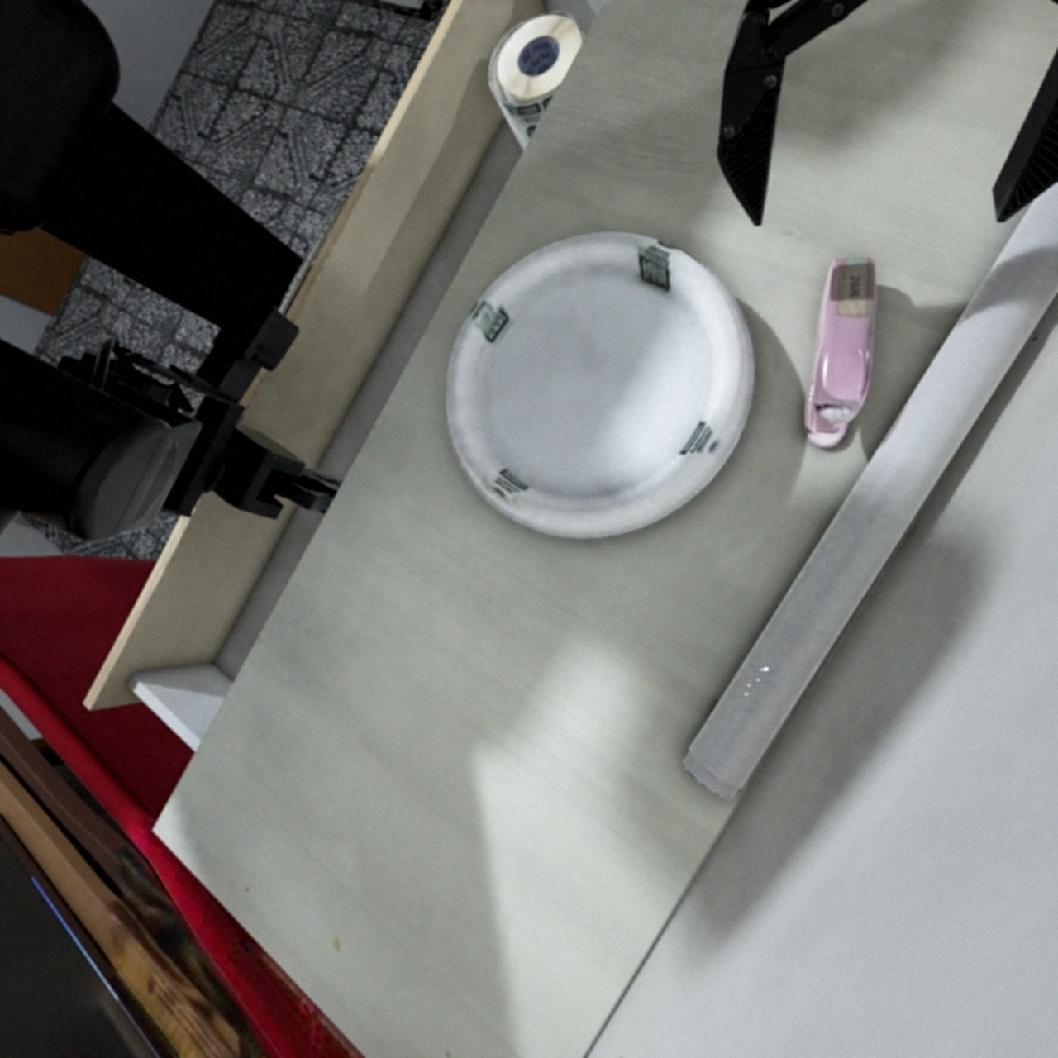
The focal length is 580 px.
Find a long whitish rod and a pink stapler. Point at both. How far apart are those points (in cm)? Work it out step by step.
Long whitish rod: at (913, 459), depth ≈ 31.9 cm
Pink stapler: at (840, 381), depth ≈ 32.2 cm
Offset across the image ≈ 5.8 cm
Depth offset = 32.2 − 31.9 = 0.3 cm
Distance = √(offset across the image² + depth offset²) = √(5.8² + 0.3²) = 5.8 cm
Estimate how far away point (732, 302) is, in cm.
35.9
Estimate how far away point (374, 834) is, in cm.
43.0
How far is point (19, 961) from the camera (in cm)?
53.9
